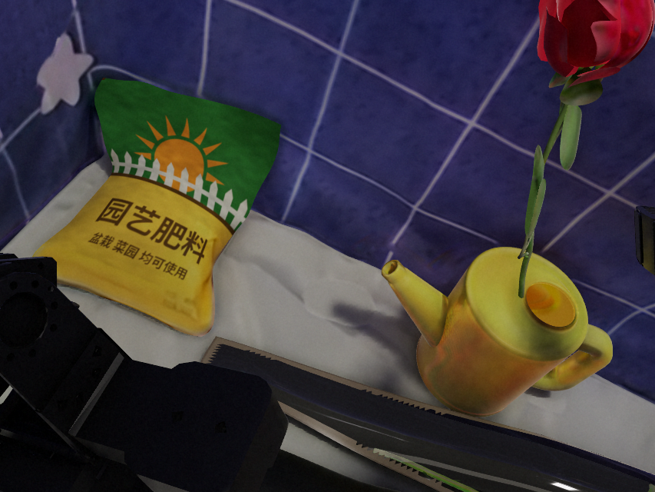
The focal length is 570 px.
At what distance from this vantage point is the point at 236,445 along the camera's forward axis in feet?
0.668

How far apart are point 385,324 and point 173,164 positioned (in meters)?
0.247

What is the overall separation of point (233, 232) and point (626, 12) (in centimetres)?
36.3

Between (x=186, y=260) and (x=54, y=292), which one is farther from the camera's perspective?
(x=186, y=260)

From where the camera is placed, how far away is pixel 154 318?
18.84 inches

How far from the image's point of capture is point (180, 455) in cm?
20.5

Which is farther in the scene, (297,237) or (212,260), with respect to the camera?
(297,237)

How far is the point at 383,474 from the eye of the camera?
44.5 cm

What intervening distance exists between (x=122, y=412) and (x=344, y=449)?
0.265m

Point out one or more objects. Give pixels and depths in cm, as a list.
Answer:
- yellow watering can (460, 340): 43.5 cm

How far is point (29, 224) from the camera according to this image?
505mm

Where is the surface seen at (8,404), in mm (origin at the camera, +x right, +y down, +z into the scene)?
(-144, 72, 251)

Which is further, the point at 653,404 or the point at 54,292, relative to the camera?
the point at 653,404

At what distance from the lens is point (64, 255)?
473 millimetres

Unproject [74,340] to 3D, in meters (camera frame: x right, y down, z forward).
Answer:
(-0.100, 0.038, 0.221)

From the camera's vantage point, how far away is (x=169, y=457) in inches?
8.08

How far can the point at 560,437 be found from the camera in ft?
1.632

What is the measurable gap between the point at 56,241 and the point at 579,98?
1.344 feet
